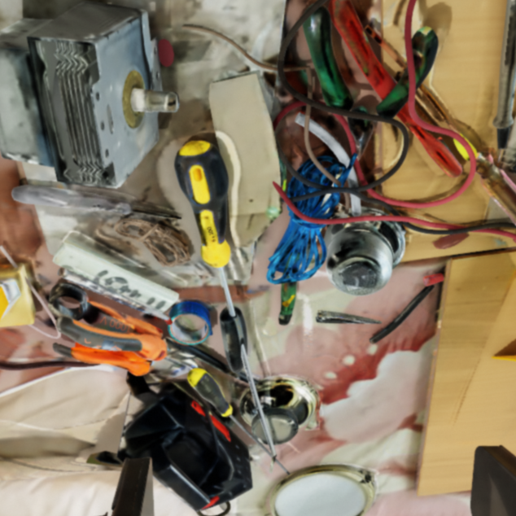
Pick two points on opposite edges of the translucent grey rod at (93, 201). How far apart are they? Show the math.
Real size ≈ 12.2 cm
Edges: (11, 192), (150, 208)
Size in the image = √((150 - 11)² + (208 - 192)²) = 140 px
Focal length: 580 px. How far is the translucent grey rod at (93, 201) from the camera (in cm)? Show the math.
Depth = focal length × real size / size in the image = 580 × 12.2 / 140 = 50.5 cm
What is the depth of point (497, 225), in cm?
56.1
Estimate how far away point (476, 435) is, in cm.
80.3
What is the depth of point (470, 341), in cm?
68.2
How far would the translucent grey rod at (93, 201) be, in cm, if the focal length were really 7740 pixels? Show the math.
Depth = focal length × real size / size in the image = 7740 × 12.2 / 140 = 674.5 cm
